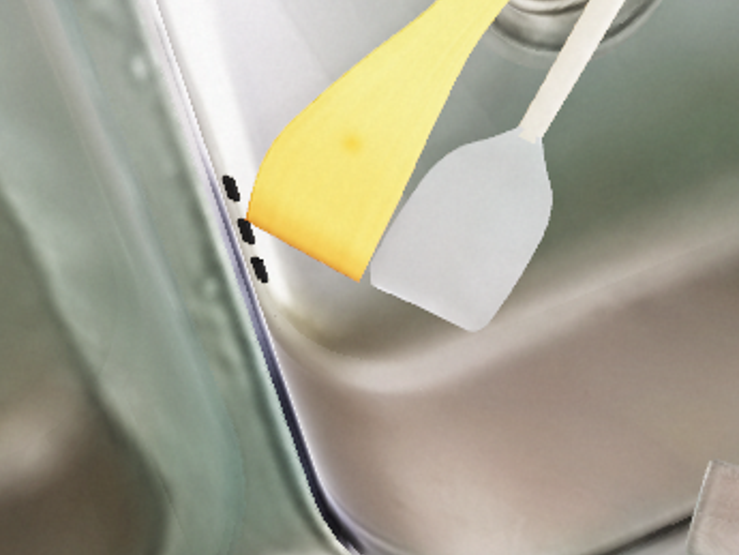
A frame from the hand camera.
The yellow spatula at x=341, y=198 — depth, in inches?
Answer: Roughly 21.6 inches.
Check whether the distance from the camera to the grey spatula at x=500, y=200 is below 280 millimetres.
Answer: No.
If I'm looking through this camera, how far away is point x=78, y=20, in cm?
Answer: Its depth is about 34.0 centimetres.
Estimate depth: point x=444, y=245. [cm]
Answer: Approximately 58.8 centimetres.
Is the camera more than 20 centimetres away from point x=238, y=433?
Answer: Yes.
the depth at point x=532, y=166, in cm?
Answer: About 57.3 centimetres from the camera.
